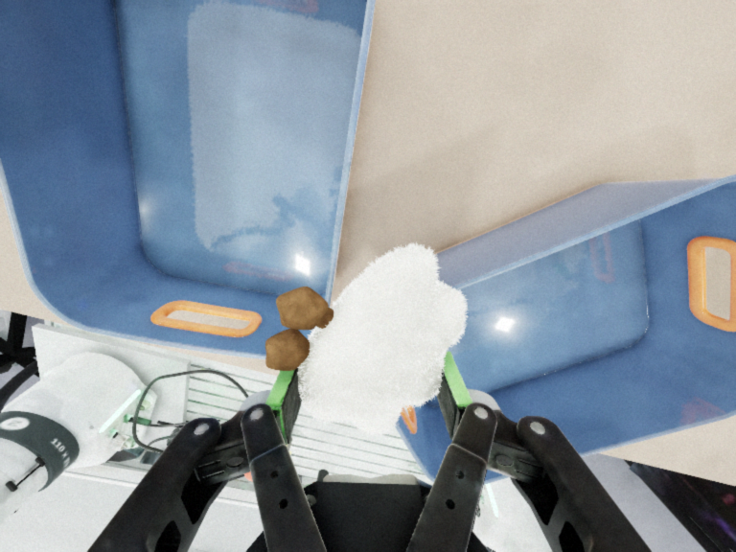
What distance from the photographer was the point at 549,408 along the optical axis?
269 mm

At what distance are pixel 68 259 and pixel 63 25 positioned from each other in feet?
0.49

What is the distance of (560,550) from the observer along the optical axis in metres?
0.08

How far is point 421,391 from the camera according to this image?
0.407 feet

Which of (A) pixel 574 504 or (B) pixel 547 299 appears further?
(B) pixel 547 299

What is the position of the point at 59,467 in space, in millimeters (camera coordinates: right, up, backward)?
(-427, -265, -365)

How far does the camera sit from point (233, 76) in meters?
0.20

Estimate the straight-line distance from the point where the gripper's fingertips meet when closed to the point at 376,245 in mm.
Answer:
132

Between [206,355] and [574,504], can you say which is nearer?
[574,504]

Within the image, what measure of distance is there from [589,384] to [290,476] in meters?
0.32

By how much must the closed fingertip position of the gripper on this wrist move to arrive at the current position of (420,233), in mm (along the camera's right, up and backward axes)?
(51, 90, -101)

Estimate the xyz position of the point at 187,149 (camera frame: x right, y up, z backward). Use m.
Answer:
(-0.152, 0.107, -0.222)

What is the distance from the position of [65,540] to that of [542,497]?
1030 mm

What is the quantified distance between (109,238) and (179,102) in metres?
0.13

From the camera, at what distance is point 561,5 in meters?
0.20

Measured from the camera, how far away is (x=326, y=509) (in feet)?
0.25

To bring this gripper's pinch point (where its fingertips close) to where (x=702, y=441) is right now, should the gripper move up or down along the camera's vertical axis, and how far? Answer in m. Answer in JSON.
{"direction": "down", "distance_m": 0.173}

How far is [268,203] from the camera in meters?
0.24

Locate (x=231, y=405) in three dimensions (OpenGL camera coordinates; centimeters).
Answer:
(-27.5, -26.1, -53.0)

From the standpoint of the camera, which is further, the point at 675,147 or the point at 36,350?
the point at 36,350

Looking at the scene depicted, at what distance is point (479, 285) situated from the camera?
0.26 metres

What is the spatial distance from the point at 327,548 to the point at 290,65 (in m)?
0.27

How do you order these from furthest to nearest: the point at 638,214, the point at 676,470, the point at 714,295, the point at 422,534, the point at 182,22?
the point at 676,470 > the point at 714,295 > the point at 182,22 > the point at 638,214 > the point at 422,534

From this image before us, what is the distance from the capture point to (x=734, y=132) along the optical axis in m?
0.23

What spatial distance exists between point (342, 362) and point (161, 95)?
0.26 meters

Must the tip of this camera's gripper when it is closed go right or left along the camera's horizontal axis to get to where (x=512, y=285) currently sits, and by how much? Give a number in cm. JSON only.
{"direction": "right", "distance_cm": 14.3}

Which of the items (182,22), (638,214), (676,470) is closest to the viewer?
(638,214)
